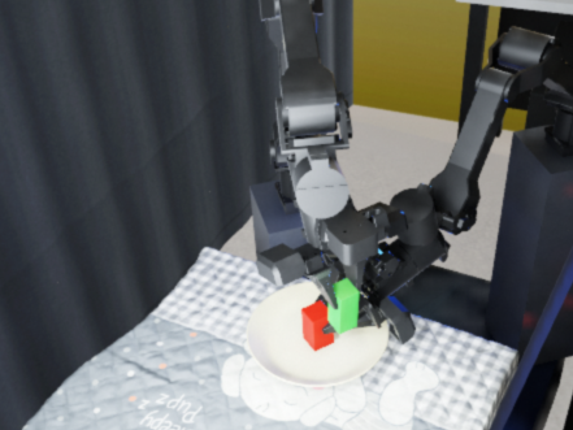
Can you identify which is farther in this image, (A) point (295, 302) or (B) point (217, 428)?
(A) point (295, 302)

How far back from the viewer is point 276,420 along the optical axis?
1077mm

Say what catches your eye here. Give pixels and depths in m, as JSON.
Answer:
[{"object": "red block", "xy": [312, 313], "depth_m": 1.139}, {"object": "green block", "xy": [341, 315], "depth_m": 1.046}]

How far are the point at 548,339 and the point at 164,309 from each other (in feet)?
2.915

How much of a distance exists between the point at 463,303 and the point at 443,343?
31.44 inches

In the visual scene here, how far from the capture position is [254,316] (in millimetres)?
1192

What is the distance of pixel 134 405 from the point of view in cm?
110.3

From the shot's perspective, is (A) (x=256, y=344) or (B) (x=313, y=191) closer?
(B) (x=313, y=191)

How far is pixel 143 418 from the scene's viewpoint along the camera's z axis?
1086 millimetres

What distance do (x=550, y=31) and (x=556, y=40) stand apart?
1.436 m

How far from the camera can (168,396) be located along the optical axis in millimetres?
1112

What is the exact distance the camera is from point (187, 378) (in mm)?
1136

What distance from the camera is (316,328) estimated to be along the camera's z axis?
113.4 cm

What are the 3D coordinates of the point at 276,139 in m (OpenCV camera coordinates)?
(-0.016, -0.117, 1.306)

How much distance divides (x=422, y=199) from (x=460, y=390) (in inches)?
10.04

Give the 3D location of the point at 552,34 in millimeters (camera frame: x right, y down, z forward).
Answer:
(786, -533, 2534)

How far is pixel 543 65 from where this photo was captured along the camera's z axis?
1165 millimetres
